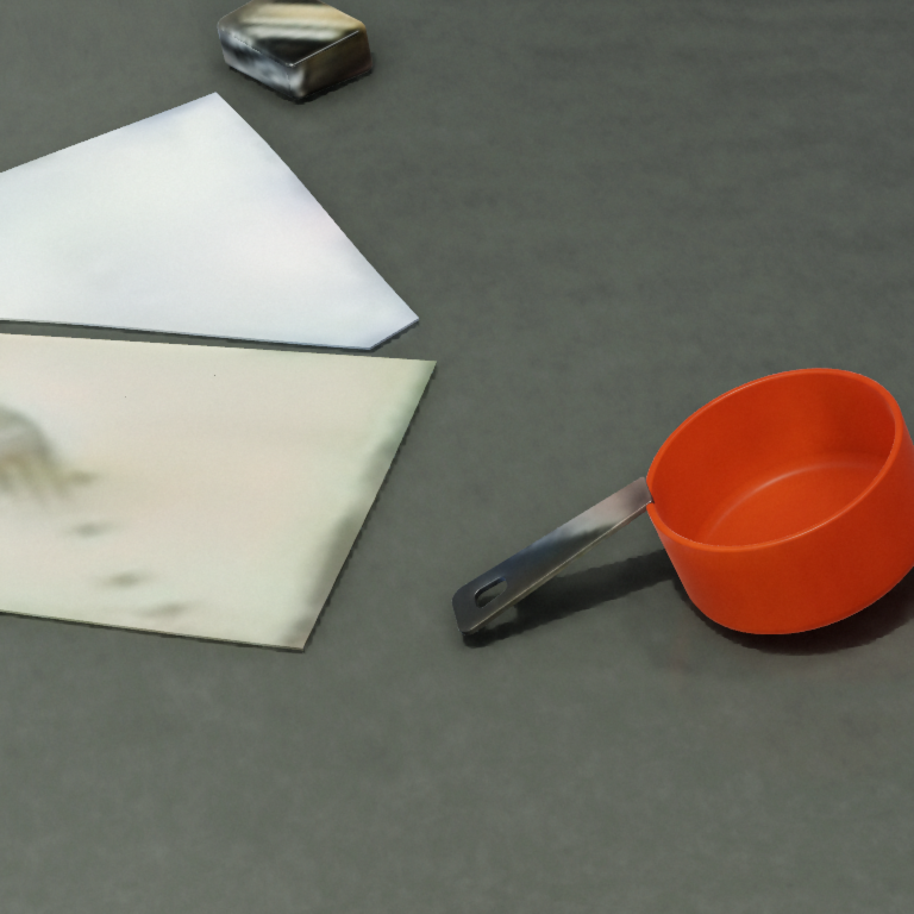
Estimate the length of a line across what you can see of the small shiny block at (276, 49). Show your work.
True span ≈ 5.2 cm
Opposite edges: (222, 49), (370, 49)
Apparent span = 370 - 222 = 148 px
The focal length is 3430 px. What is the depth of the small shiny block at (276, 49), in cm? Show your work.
Distance = focal length * true span / apparent span = 3430 * 5.2 / 148 = 120.5 cm
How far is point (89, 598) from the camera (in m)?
0.956
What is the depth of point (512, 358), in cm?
102.1
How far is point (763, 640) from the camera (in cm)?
90.8
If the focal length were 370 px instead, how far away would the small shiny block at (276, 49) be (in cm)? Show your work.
Distance = focal length * true span / apparent span = 370 * 5.2 / 148 = 13.0 cm
